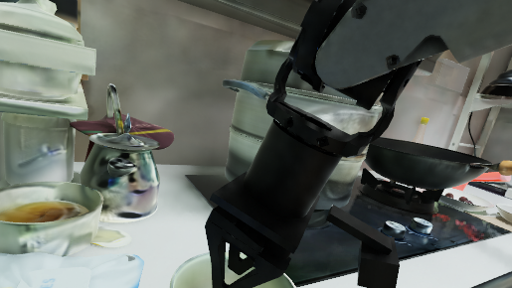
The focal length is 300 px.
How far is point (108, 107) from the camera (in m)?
0.538
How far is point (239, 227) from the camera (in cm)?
21.4
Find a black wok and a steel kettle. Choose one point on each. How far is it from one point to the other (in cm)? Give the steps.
Black wok: at (404, 164), depth ≈ 70.1 cm
Steel kettle: at (128, 173), depth ≈ 43.4 cm
Difference across the image ≈ 54.1 cm
Depth difference = 70.1 - 43.4 = 26.7 cm
Total distance = √(difference across the image² + depth difference²) = √(54.1² + 26.7²) = 60.3 cm
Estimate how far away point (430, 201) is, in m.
0.846
